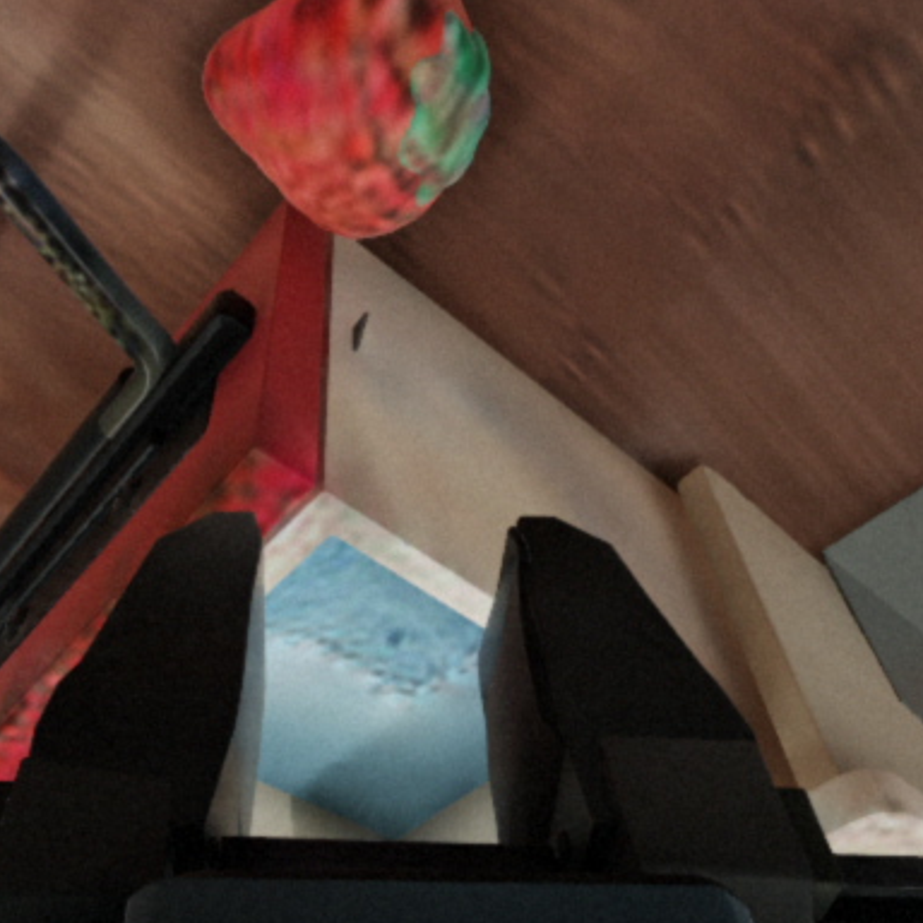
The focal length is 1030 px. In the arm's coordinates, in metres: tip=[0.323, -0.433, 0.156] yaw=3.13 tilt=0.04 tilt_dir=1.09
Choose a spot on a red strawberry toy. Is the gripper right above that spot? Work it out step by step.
Red strawberry toy: at (337, 70)
Going straight down, the gripper lands at: (357, 223)
Gap right in the image ≈ -0.003 m
Gap up in the image ≈ 0.040 m
Image right, in the arm's axes = (cos(yaw), sin(yaw)) = (cos(3.13), sin(3.13)) = (-1.000, 0.012)
Image up, in the arm's axes = (-sin(yaw), cos(yaw)) = (-0.012, -1.000)
Move = gap right × image right + gap up × image up = -0.003 × (-1.000, 0.012) + 0.040 × (-0.012, -1.000) = (0.003, -0.040) m
Goal = tip + move = (0.323, -0.433) + (0.003, -0.040) = (0.326, -0.473) m
Distance to move = √(0.003² + (-0.040)²) = 0.040 m
Lined up (within 0.02 m)? 0.040 ≥ 0.02, so no
